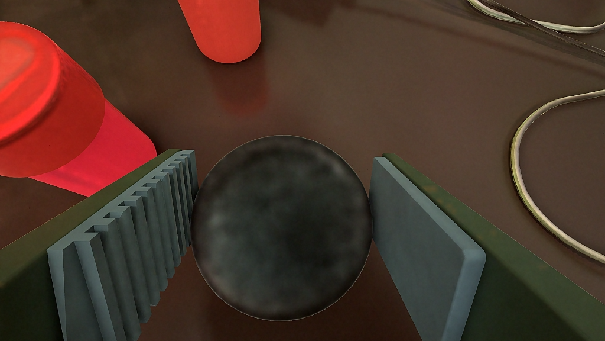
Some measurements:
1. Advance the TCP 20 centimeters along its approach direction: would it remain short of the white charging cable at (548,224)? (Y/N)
N
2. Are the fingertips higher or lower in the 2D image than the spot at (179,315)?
higher
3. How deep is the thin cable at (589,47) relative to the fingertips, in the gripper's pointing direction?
13.7 centimeters
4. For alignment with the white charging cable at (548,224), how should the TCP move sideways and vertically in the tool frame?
right by 15.6 centimeters, then down by 5.3 centimeters
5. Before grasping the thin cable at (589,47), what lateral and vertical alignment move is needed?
right by 22.4 centimeters, then up by 4.9 centimeters
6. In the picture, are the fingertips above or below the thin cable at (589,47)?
below
